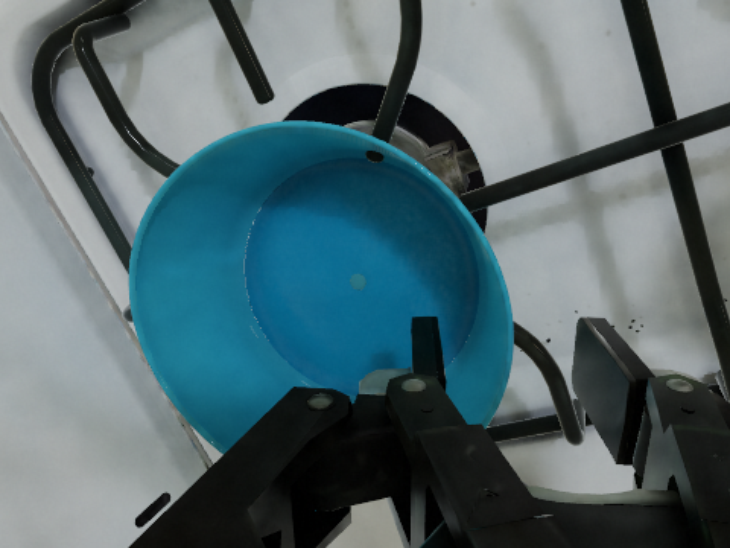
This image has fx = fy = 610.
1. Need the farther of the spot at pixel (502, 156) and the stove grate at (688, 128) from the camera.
The spot at pixel (502, 156) sits farther back.
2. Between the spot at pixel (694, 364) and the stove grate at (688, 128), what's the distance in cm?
It's about 11.4 cm.
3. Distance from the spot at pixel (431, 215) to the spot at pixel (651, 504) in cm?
About 13.3 cm apart.
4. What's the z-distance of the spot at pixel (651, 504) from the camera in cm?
I'd estimate 9.2 cm.
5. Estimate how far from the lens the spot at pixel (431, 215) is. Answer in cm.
Roughly 21.1 cm from the viewpoint.
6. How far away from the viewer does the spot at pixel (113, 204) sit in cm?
About 28.6 cm.
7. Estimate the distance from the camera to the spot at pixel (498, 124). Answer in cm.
I'd say 24.0 cm.
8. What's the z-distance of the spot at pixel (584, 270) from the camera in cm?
Estimated at 25.4 cm.
